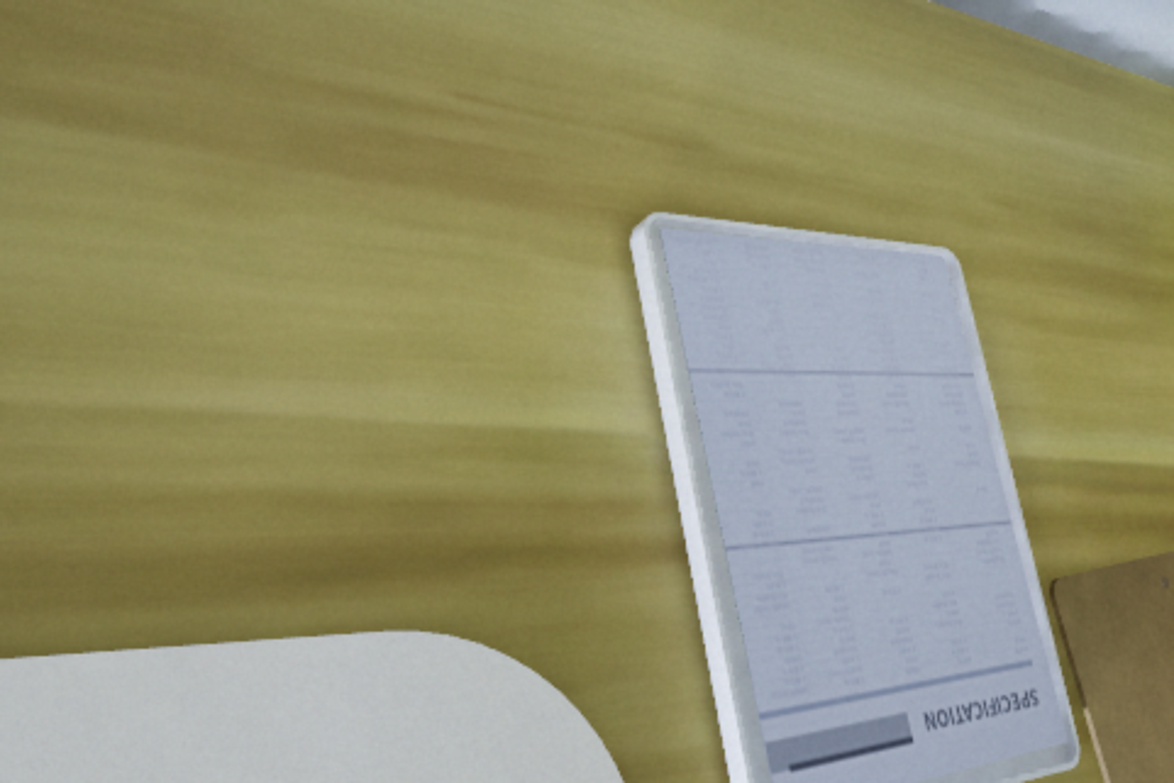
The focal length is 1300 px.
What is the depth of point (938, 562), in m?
0.501
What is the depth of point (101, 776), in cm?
31.4
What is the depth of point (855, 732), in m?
0.451
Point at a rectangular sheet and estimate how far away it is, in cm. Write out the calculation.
Pixel: (818, 471)
Edges: (810, 244), (923, 780)
Span in the image = √((923 - 810)² + (780 - 244)²) = 548 px
Physical span ≈ 20.7 cm
Distance from the camera = focal length · physical span / span in the image = 1300 · 20.7 / 548 = 49.1 cm
